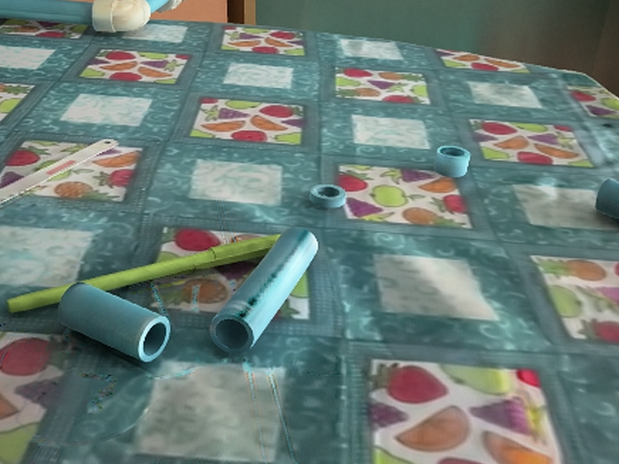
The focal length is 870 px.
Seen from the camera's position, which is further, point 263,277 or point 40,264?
point 40,264

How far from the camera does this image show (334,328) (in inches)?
16.10

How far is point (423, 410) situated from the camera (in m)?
0.360

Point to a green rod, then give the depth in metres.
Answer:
(114, 278), 0.418 metres

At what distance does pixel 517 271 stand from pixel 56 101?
0.368 metres

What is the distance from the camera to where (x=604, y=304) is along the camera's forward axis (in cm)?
44.8

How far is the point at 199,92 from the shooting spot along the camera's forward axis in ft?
2.260

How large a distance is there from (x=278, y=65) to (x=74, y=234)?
347mm

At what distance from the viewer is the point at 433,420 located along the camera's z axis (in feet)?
1.165

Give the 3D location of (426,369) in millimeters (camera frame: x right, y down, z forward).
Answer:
(52, 61, 386)

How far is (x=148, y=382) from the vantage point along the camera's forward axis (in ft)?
1.189

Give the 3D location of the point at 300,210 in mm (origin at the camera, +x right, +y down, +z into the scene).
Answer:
(-5, -13, 517)

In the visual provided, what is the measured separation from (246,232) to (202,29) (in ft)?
1.390

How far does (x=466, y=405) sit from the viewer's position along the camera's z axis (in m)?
0.366

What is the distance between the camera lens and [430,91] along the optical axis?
0.736 meters

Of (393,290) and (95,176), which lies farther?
(95,176)

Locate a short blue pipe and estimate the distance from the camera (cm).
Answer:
(281,264), 41.6 cm

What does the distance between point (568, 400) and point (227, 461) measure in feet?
0.494

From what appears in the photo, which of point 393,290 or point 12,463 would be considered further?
point 393,290
